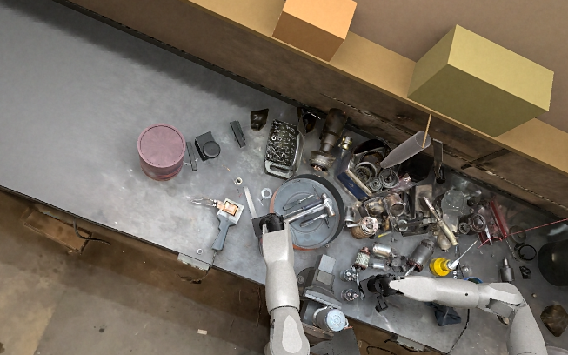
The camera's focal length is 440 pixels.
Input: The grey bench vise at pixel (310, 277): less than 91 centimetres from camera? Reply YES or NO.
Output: NO
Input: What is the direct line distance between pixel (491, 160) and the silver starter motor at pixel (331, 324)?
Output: That's roughly 102 centimetres.
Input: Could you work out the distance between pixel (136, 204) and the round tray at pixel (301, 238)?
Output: Just about 68 centimetres.
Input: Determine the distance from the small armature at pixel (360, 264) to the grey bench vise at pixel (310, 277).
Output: They're about 23 centimetres apart.
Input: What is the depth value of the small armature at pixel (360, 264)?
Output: 183 centimetres, roughly.
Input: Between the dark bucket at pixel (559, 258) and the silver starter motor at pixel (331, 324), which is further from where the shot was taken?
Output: Looks like the dark bucket.
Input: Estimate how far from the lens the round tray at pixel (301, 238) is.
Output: Estimated at 184 centimetres.
